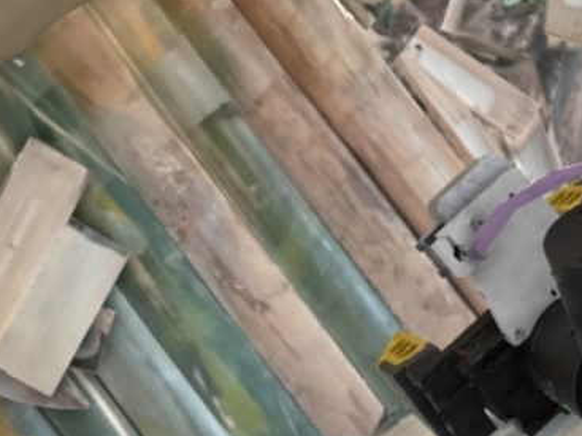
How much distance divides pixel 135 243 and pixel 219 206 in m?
0.07

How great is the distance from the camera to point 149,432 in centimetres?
132.3

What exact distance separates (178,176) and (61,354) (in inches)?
6.05

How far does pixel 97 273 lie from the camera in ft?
4.29

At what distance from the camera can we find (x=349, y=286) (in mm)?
1345

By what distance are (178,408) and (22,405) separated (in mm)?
111

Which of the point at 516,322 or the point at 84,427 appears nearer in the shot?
the point at 516,322

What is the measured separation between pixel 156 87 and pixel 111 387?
0.22m

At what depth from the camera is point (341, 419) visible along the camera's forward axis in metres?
1.34

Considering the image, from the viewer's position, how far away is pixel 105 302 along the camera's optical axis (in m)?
1.32

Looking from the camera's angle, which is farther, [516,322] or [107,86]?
[107,86]

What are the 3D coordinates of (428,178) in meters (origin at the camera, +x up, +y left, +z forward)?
(0.029, -0.099, 1.338)

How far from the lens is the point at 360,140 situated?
1.34 m

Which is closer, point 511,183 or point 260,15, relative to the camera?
point 511,183

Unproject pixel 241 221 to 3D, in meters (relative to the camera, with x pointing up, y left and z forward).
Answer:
(-0.002, 0.036, 1.337)

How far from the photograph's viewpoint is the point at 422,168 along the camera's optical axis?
133.8 cm

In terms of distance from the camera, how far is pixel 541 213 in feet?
2.91
